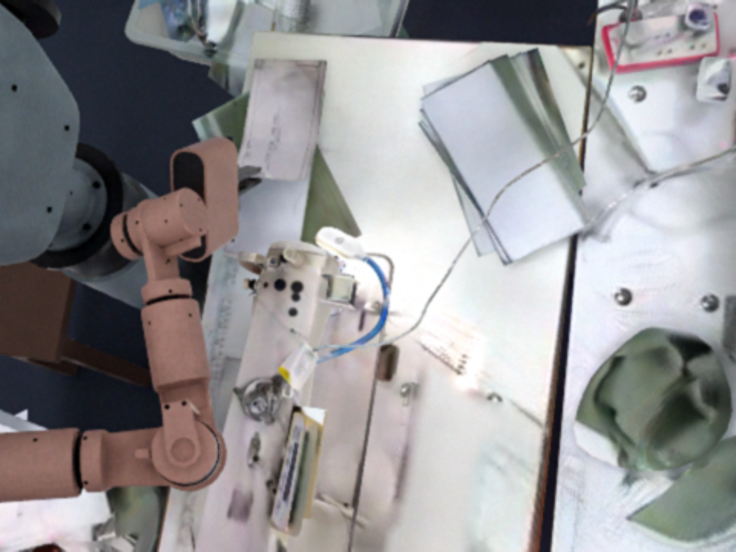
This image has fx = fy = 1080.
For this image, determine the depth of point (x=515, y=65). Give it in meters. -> 1.63 m.
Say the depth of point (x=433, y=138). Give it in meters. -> Somewhere near 1.64 m.
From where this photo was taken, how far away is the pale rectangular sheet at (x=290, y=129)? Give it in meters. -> Somewhere near 1.69 m.
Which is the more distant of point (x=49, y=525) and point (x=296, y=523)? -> Point (x=49, y=525) lies farther out.
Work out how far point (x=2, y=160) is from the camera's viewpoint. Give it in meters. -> It's about 1.19 m away.
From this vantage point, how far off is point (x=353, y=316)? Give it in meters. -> Roughly 1.61 m.
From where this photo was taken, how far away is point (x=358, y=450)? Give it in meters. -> Approximately 1.57 m.
